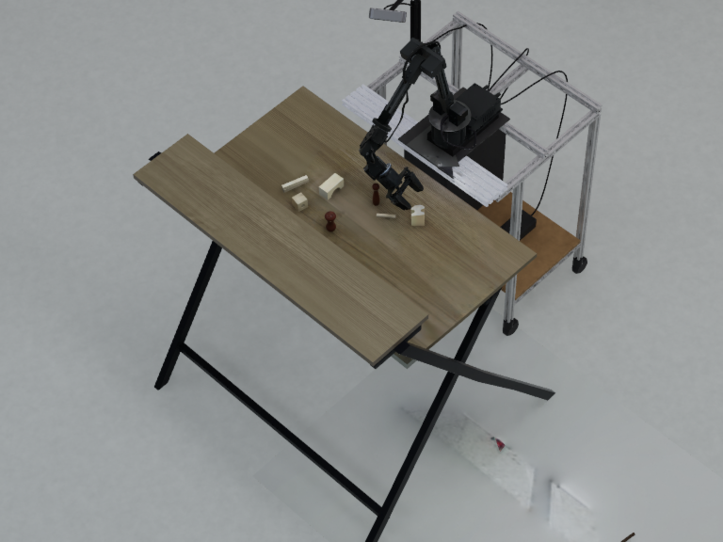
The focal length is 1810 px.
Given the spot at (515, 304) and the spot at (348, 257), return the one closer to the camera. The closer one is the spot at (348, 257).
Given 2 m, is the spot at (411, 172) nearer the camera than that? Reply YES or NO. NO
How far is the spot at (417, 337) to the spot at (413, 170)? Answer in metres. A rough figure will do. Around 0.5 m.
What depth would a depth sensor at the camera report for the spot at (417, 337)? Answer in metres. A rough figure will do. The depth is 4.2 m.
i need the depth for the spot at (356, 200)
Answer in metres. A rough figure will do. 4.5 m.
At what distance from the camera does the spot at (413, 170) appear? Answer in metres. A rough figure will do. The spot at (413, 170) sits about 4.5 m away.
